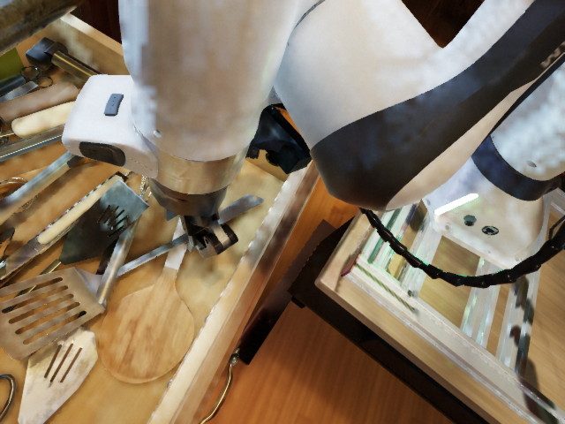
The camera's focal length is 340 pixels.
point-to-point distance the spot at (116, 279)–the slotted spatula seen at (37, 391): 4.9 inches
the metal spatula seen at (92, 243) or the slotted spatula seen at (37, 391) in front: the slotted spatula
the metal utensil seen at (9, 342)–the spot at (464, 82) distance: 15.8 inches
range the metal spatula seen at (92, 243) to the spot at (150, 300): 3.8 inches
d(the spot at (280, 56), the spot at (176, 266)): 12.7 inches
